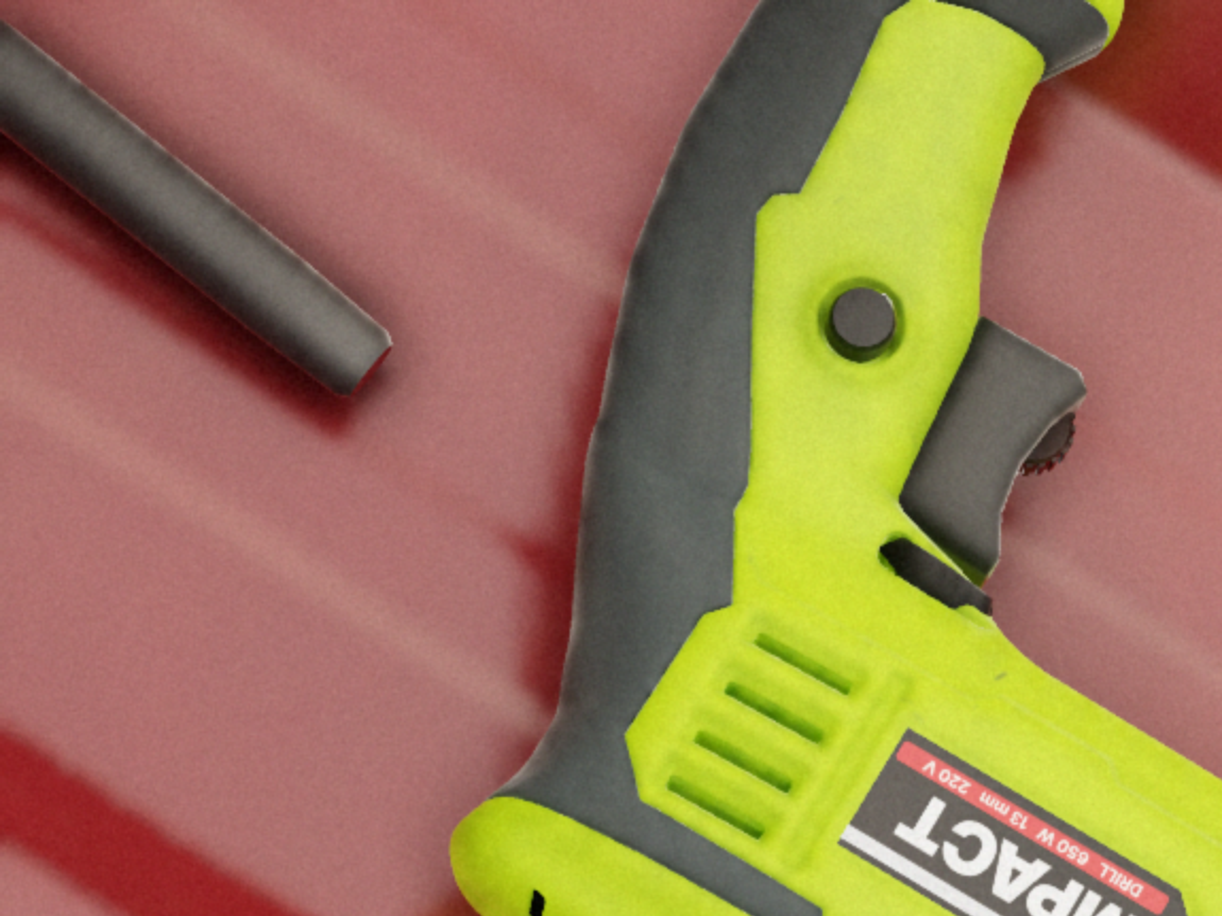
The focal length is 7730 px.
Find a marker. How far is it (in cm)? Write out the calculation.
Location: (260, 268)
Endpoints: (146, 246), (201, 177)
Apparent size = sqrt((201 - 146)^2 + (246 - 177)^2) = 88 px
Actual size ≈ 1.5 cm
Depth = focal length * actual size / apparent size = 7730 * 1.5 / 88 = 131.8 cm
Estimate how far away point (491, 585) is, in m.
1.282
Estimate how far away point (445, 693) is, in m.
1.276
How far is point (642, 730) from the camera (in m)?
1.220
